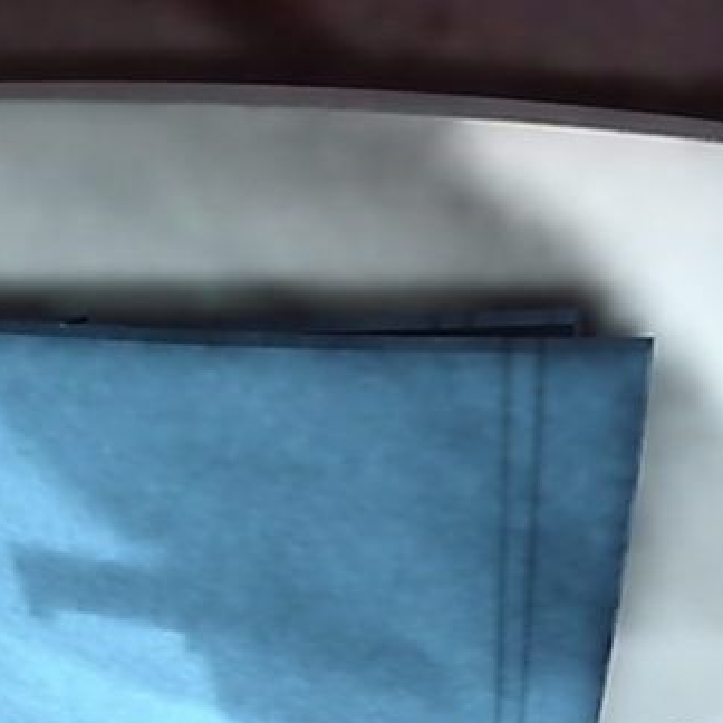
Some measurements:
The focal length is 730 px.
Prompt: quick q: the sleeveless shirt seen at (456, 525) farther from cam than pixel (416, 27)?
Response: Nope

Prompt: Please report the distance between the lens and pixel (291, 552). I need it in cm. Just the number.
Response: 10.9

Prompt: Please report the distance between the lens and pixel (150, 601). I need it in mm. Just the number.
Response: 120

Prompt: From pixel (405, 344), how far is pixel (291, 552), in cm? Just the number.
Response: 4.0

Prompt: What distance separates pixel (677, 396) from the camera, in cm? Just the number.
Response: 9.7

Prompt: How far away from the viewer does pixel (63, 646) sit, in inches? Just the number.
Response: 5.2

